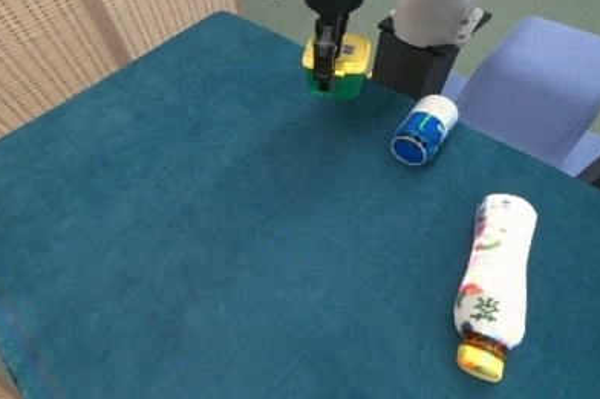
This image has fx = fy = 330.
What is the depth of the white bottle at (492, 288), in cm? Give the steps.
Physical size ~ 19.2 cm
Edge pixels: (486, 351), (503, 194)
Size in the image = sqrt((503 - 486)**2 + (351 - 194)**2) = 158 px
Distance from the camera = focal length * physical size / size in the image = 330 * 19.2 / 158 = 40.1 cm
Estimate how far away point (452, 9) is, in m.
0.65
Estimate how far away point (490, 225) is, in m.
0.41
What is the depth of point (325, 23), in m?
0.40
